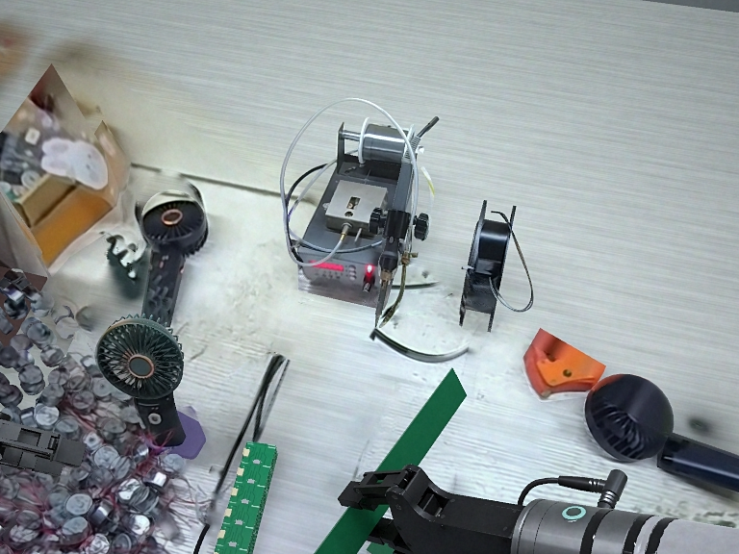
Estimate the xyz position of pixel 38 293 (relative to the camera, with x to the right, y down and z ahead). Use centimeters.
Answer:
(-40.3, 2.1, 87.3)

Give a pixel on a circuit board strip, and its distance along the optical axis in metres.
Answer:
(429, 428), 0.577 metres

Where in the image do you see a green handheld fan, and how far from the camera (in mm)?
(159, 356), 696 mm

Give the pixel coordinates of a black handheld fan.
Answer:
(168, 214)

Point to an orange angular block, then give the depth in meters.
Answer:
(573, 375), 0.818 meters

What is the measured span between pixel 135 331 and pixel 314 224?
0.950ft

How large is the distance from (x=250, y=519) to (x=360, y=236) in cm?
35.5

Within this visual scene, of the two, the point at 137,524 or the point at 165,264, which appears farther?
the point at 165,264

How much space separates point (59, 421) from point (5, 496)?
0.093 m

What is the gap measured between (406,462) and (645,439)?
0.319 metres

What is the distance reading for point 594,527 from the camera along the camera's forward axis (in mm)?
380

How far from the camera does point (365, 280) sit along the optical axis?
87.4 cm

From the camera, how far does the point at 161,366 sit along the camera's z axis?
2.301 feet

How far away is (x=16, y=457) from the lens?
57.4 centimetres

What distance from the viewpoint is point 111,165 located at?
3.384ft

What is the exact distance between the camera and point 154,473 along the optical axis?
0.743 metres

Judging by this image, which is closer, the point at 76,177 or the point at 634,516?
the point at 634,516

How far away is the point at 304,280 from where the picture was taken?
905mm

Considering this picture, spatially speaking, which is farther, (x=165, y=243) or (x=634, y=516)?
(x=165, y=243)

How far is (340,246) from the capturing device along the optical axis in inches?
34.37

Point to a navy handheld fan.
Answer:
(627, 423)

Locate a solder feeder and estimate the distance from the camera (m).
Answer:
(368, 215), 0.870 m

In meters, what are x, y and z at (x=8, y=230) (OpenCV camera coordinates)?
(-0.441, -0.057, 0.874)
